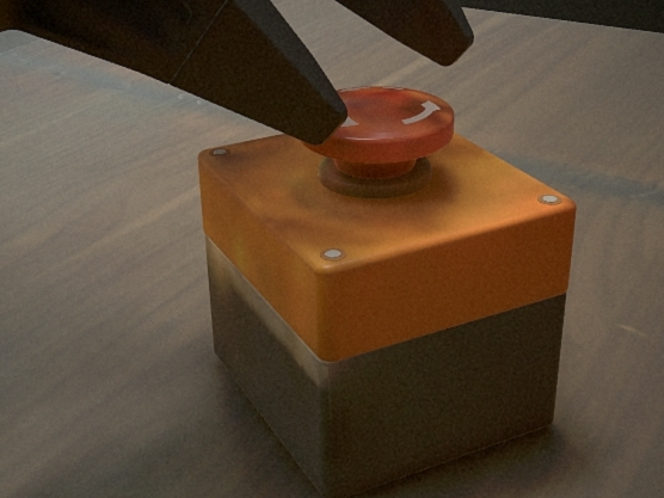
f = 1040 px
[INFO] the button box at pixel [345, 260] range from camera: 9in
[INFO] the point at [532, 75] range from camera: 21in
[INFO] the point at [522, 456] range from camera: 10in
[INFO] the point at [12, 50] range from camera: 23in
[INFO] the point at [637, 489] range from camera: 10in
